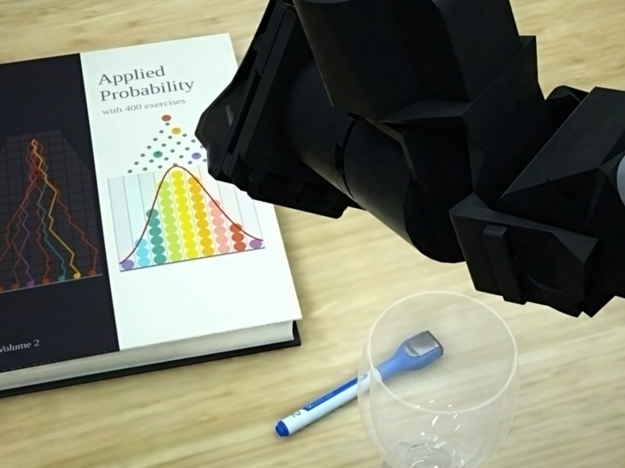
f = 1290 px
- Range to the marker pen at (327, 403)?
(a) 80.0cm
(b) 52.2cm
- a
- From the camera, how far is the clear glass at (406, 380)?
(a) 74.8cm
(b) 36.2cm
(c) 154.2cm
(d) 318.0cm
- a
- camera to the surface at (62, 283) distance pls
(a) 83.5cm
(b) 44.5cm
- a
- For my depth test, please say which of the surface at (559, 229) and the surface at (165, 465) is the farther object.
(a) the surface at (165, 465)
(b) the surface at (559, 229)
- a
